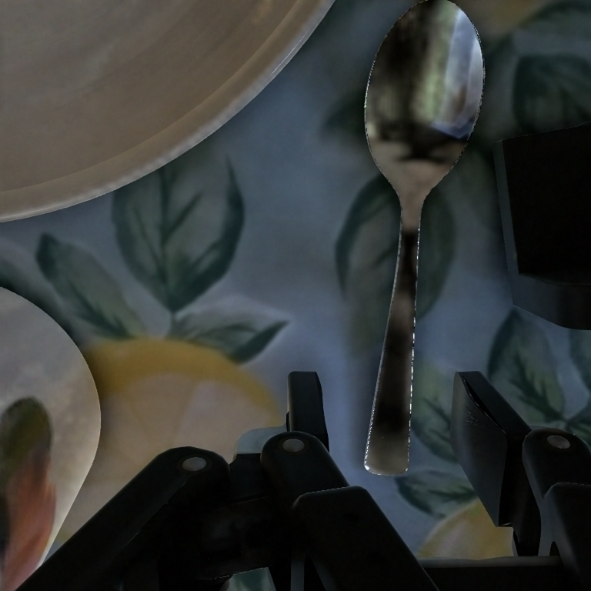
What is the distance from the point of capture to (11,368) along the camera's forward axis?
0.15 metres

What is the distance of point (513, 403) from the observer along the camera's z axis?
19.7cm

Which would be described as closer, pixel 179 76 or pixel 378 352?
pixel 179 76

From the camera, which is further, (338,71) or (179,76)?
(338,71)

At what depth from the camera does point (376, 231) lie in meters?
0.18

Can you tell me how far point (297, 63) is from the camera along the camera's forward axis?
16.9 cm

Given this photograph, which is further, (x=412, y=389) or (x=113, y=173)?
(x=412, y=389)

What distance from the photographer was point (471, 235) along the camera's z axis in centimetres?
18.3

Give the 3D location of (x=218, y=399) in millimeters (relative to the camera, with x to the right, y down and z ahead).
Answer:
(-23, 31, 193)

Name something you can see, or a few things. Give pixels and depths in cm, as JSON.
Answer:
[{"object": "metal spoon", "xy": [419, 55], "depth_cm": 15.7}]

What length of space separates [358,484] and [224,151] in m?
0.11

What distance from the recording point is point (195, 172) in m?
0.17

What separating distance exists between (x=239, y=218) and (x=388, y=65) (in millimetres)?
56

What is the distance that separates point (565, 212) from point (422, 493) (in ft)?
0.32

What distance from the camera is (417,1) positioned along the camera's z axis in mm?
165

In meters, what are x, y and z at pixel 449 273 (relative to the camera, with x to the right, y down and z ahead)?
(0.044, -0.006, 0.185)

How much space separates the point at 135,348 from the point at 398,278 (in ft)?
0.26

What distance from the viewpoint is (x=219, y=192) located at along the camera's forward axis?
0.18 meters
